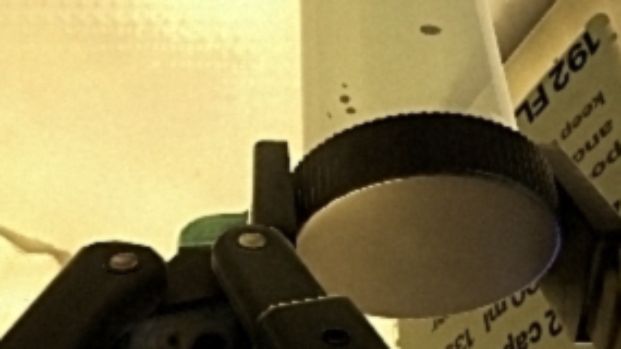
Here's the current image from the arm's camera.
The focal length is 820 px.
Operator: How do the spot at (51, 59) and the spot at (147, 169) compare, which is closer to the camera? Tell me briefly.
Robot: Should be the spot at (51, 59).
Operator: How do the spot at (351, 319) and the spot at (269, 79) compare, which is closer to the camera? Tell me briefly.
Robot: Should be the spot at (351, 319).
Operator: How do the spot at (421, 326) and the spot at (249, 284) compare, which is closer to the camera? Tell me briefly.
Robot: Should be the spot at (249, 284).
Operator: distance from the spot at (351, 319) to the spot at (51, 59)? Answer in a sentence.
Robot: It's about 264 mm.
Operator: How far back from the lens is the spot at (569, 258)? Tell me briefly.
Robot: Around 145 mm.
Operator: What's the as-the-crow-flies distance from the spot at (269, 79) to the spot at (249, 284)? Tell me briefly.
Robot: Somewhere around 240 mm.
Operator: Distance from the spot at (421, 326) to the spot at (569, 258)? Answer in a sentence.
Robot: The distance is about 221 mm.
